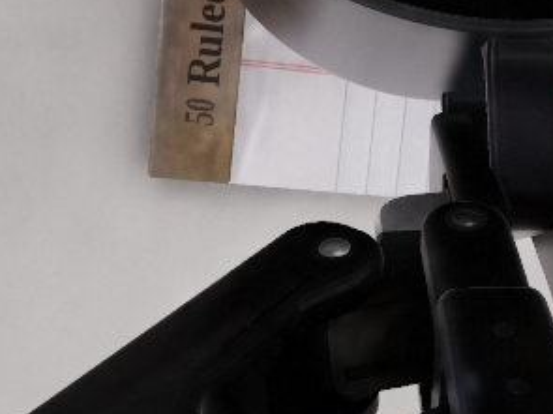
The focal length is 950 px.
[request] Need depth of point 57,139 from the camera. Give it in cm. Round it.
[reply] About 26 cm.
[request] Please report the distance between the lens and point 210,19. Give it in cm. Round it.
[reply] About 25 cm.
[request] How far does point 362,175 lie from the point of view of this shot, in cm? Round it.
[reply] About 26 cm.
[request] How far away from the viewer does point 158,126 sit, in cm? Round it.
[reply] About 25 cm.
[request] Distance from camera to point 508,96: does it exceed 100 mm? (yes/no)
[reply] Yes.
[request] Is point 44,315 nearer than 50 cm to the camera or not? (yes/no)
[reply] Yes.
